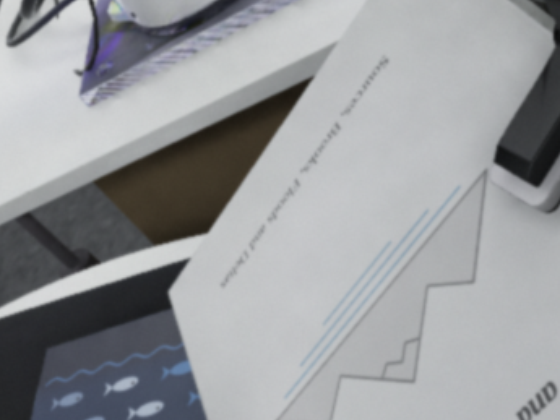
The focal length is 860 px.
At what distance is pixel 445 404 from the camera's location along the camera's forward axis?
0.233 meters

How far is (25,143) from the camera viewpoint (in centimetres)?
75.6

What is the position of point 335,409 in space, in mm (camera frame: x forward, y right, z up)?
(268, 17, -63)

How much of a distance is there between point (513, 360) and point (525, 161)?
5.0 cm

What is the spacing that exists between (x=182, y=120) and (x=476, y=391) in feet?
1.514

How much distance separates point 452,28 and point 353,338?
0.104 m

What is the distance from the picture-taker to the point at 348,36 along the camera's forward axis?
32.7cm

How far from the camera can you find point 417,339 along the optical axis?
0.249 metres

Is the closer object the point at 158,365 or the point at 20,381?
the point at 158,365

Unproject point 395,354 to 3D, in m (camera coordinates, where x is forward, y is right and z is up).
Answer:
(0.254, 0.034, -0.043)

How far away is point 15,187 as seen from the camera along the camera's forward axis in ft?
2.345

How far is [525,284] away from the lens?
0.225 metres

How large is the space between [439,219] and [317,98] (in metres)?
0.092

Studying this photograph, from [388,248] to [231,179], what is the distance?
645 mm

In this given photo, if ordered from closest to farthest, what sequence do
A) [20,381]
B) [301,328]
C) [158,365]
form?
[301,328], [158,365], [20,381]

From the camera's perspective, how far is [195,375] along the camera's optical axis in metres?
0.340

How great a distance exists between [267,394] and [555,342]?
0.117 m

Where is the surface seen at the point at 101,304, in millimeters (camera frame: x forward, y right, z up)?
(596, -126, -67)

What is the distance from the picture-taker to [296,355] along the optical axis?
29.2 centimetres

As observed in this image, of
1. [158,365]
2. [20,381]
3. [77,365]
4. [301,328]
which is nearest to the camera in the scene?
[301,328]

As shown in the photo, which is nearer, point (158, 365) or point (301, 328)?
point (301, 328)

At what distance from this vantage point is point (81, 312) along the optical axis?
60.1 centimetres

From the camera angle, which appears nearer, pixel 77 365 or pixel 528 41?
pixel 528 41
